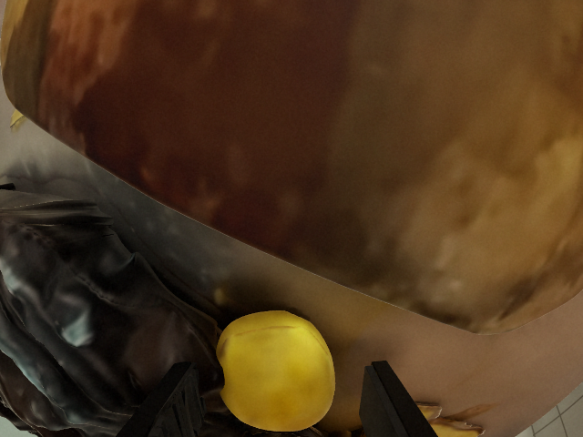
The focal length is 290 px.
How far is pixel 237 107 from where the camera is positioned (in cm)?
7.0

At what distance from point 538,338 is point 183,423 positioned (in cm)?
18.0

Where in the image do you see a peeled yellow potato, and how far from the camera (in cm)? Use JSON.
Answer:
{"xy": [297, 396], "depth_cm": 9.6}

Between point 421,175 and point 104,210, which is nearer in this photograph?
point 421,175

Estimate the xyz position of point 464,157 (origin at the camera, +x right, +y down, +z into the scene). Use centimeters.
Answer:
(4.4, -1.6, 6.3)

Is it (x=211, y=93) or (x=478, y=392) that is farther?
(x=478, y=392)

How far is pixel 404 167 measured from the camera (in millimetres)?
68

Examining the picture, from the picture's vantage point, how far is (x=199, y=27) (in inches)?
2.43

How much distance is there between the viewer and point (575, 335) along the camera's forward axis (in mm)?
103

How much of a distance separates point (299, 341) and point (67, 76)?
13.6cm

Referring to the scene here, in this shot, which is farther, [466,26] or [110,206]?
[110,206]

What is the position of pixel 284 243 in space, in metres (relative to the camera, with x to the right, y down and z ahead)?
(-0.002, 0.007, 0.085)

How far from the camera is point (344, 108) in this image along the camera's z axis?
0.065 metres

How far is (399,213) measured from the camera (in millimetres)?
73

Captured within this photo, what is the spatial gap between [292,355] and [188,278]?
67mm

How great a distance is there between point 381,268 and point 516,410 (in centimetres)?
21.3

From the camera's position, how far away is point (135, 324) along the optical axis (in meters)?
0.095

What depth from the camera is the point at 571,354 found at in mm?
109
